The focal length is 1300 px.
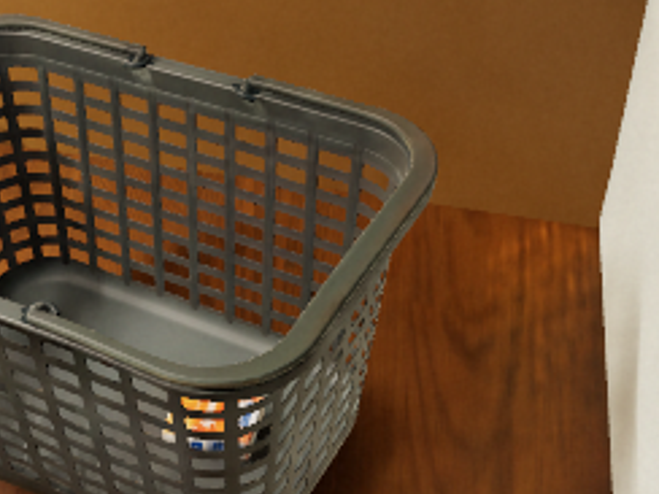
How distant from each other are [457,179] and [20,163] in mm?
430

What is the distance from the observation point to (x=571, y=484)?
3.475 feet

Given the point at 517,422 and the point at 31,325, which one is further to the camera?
the point at 517,422

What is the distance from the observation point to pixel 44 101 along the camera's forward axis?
108.7 centimetres

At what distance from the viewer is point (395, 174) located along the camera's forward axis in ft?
3.120

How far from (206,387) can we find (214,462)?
0.290 metres

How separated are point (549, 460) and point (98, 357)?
1.464ft

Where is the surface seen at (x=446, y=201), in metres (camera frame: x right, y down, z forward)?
(0.114, -0.045, 1.317)

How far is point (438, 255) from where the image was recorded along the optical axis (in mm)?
1265

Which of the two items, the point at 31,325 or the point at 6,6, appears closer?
the point at 31,325

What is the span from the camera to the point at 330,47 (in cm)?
123.5

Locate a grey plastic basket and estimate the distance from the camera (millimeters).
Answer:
[4, 368], 879 millimeters

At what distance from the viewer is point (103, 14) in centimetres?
126.4

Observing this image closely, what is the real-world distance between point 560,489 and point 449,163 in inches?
14.36

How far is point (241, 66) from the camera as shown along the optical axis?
4.162 ft

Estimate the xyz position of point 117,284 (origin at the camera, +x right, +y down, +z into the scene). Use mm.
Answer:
(-193, 34, 1174)

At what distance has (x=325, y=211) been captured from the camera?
1312 mm

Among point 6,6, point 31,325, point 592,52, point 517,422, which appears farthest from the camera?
point 6,6
